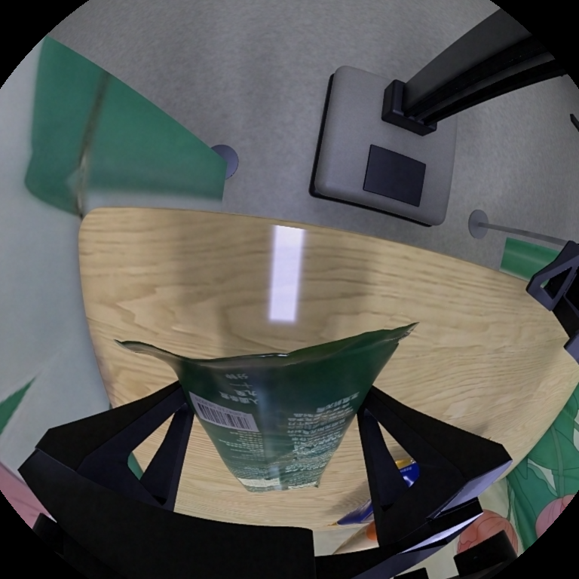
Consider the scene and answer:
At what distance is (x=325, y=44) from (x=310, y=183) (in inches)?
26.14

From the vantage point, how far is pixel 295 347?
17.7cm

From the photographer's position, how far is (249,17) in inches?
21.61

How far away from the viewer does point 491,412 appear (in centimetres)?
23.1

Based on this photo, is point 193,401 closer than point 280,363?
No

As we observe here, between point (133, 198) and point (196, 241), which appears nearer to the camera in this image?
point (196, 241)

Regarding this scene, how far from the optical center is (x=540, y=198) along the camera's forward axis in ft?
2.653

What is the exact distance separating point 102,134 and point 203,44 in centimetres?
100.9

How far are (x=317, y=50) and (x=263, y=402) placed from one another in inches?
44.76

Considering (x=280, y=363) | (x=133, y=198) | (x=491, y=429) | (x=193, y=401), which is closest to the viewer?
(x=280, y=363)

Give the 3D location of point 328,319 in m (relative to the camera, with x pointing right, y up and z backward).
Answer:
(0.028, -0.021, -0.171)

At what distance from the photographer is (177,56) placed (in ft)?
1.967

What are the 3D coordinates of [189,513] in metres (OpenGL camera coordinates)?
(-0.198, -0.443, -0.306)

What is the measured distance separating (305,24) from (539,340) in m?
1.262

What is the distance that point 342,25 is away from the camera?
0.571 m

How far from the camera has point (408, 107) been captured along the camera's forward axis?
0.463 metres

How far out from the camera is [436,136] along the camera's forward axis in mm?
588
